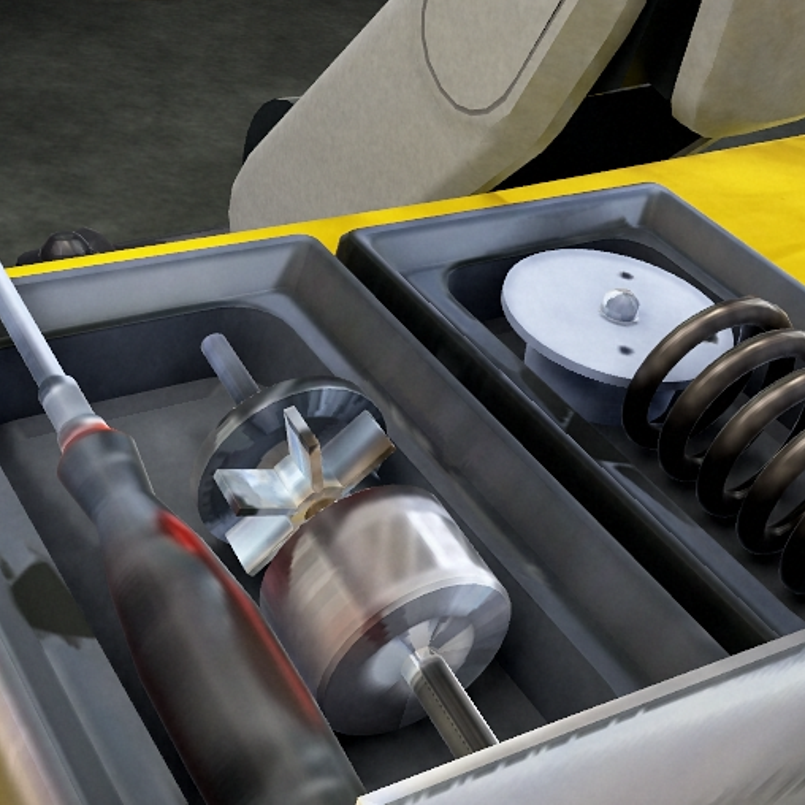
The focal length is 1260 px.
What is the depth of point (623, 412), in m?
0.325
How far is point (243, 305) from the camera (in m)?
0.320
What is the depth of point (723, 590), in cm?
25.6
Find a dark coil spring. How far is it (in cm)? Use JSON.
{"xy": [764, 325], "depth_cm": 32.3}
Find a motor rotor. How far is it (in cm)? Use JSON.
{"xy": [412, 631], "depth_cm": 23.0}
